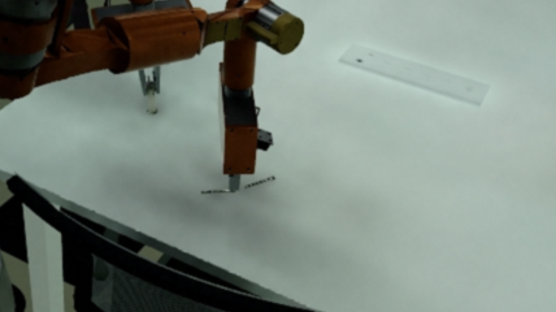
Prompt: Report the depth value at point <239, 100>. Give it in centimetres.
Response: 93

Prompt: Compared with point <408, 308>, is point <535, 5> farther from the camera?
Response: yes

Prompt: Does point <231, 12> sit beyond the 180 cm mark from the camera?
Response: no

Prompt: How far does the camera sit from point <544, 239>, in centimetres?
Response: 102

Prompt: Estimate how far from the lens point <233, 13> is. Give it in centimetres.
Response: 79

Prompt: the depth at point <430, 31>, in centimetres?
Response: 147

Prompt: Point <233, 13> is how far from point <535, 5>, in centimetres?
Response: 104

